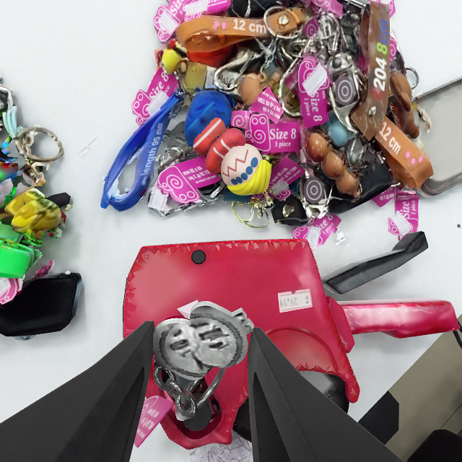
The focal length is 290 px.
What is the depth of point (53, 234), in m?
0.201
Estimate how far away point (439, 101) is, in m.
0.272
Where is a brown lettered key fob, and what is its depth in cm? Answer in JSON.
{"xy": [377, 108], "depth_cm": 21.2}
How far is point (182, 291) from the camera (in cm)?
18.3
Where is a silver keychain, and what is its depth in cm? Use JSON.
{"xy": [210, 346], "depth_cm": 10.5}
